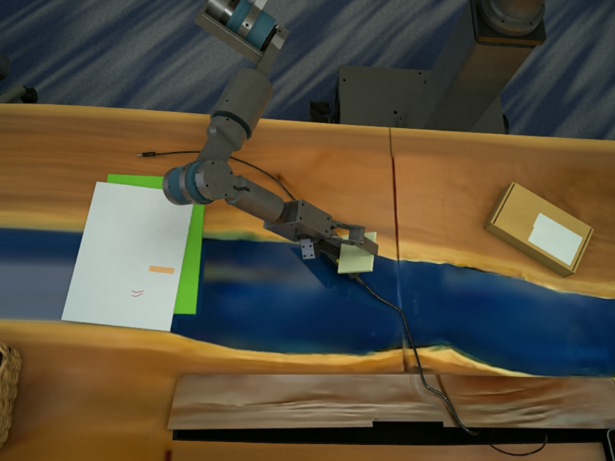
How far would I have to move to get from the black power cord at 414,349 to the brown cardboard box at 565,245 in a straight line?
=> 41.1cm.
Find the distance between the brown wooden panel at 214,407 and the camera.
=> 96.2cm.
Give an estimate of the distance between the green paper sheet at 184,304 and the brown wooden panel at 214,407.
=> 21.0cm.
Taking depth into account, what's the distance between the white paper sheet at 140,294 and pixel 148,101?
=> 116.1cm.
